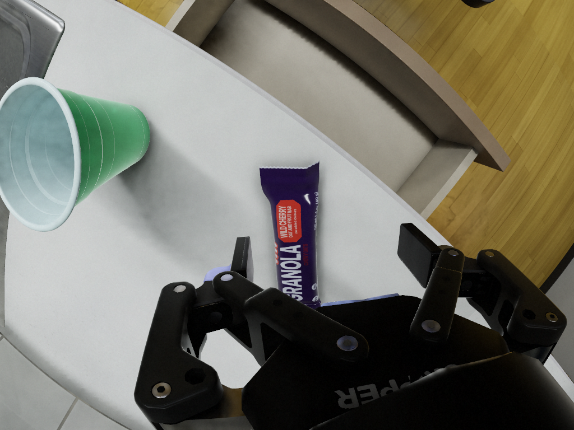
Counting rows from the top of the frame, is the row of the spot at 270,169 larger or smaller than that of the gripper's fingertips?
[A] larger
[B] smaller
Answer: [B]
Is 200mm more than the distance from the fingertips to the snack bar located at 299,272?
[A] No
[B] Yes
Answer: [B]
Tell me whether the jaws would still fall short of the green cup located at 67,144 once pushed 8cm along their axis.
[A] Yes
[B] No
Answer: [B]
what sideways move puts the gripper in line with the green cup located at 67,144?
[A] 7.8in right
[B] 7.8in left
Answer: [B]
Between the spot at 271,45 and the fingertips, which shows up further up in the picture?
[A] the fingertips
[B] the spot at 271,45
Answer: [B]
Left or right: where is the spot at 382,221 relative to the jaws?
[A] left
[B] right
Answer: [B]
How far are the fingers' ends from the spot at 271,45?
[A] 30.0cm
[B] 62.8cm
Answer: [A]
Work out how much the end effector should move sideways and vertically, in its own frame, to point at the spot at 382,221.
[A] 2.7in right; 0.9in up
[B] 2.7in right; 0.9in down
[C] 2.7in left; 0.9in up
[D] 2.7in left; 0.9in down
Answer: [B]
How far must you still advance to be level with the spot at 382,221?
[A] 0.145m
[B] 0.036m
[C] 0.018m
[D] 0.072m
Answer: [D]
